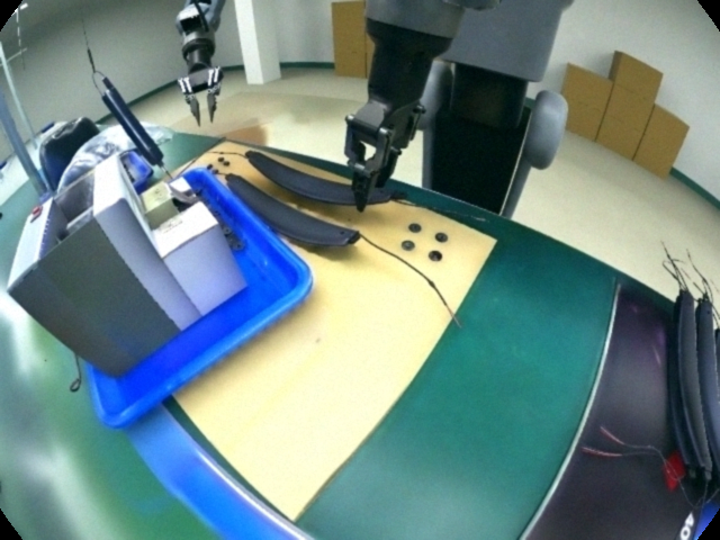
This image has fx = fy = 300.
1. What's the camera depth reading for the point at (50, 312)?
13.5 centimeters.
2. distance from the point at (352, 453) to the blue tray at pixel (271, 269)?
19.3 centimeters.
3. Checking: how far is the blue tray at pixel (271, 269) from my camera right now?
29.7 centimeters.
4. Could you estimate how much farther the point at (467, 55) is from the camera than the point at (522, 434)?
12.8 centimeters.
